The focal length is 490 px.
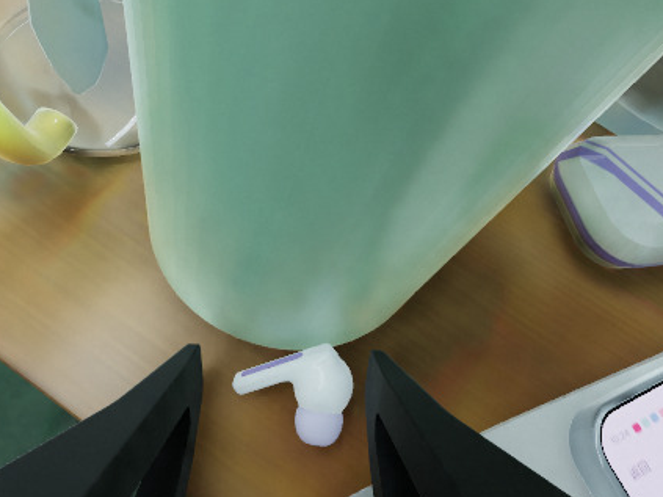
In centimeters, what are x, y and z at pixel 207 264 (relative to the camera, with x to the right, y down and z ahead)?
(-2.5, 0.3, 9.8)

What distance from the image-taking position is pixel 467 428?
0.251ft

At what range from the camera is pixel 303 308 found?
101 millimetres

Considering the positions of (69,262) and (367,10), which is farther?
(69,262)

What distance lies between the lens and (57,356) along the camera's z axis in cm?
11.6

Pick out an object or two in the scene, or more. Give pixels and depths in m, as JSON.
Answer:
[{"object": "white wireless earbud", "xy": [323, 424], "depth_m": 0.114}, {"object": "white earbud case", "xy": [634, 204], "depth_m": 0.160}]

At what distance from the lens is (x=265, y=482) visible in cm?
11.5

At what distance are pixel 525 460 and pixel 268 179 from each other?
0.102 m

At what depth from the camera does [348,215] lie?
0.236ft

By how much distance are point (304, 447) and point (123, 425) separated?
62 millimetres

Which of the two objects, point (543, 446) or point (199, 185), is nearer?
point (199, 185)

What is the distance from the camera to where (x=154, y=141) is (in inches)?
3.25

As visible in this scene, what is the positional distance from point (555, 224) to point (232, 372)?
0.122m

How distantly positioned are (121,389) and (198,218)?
57 millimetres

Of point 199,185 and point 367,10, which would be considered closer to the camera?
point 367,10

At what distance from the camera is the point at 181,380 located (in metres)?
0.092

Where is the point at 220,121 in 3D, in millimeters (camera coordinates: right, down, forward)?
(-15, -17, 64)

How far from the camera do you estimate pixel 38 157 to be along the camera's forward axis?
0.110 metres
